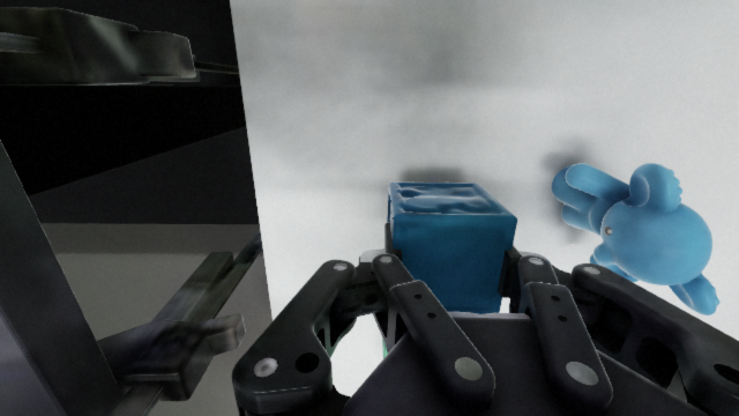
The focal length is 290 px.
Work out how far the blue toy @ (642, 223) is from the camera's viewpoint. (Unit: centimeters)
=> Maybe 13 centimetres.
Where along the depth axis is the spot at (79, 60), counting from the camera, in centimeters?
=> Estimated at 11 centimetres.
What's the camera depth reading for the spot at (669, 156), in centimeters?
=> That's 19 centimetres.
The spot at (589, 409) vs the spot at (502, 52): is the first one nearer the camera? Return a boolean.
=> True
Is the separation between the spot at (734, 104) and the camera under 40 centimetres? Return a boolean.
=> True
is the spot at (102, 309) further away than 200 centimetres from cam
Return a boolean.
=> False
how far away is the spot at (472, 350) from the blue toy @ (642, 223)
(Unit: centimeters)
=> About 12 centimetres apart.
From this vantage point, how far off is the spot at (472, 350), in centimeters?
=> Maybe 7 centimetres.
